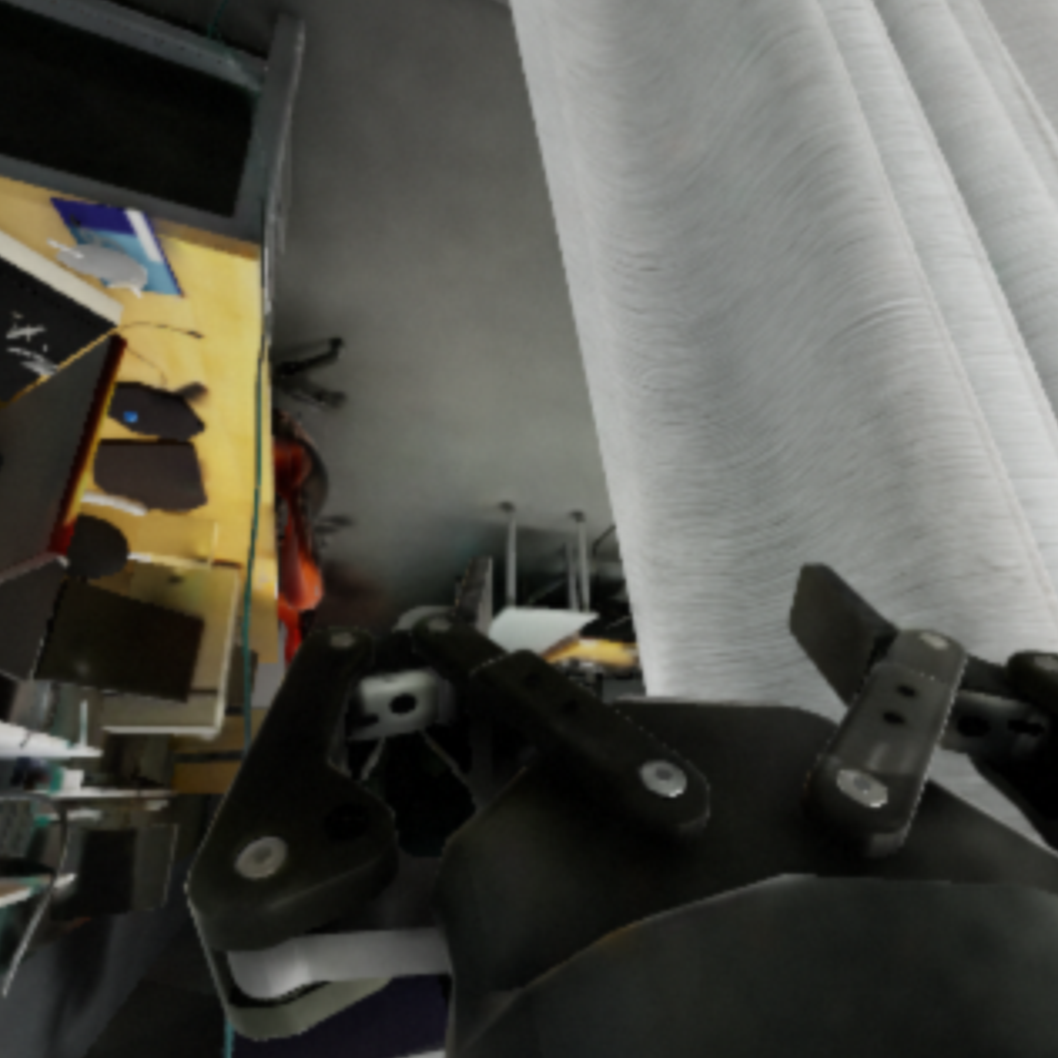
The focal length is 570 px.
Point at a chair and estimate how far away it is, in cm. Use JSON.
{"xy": [299, 540], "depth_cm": 189.1}
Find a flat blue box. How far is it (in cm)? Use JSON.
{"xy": [95, 229], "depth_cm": 96.5}
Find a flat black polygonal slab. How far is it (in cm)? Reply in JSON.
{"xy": [138, 410], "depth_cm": 139.0}
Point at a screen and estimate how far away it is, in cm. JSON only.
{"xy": [51, 423], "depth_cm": 89.1}
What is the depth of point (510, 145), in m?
1.62
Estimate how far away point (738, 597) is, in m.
0.28
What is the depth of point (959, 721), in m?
0.11
